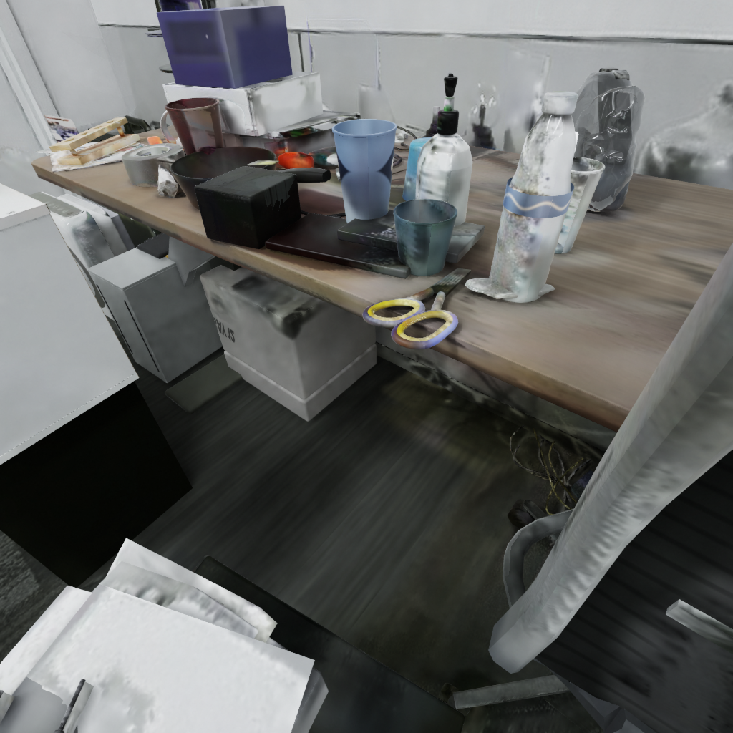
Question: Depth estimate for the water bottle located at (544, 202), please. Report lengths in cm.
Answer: 40.6

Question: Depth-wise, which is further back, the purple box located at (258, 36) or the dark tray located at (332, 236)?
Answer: purple box

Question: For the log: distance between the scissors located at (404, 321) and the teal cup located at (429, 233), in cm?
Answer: 11.4

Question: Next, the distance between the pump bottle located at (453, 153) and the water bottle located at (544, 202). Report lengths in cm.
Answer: 16.6

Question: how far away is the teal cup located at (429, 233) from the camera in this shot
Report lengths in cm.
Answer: 48.7

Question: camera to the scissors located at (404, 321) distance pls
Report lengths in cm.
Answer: 45.1

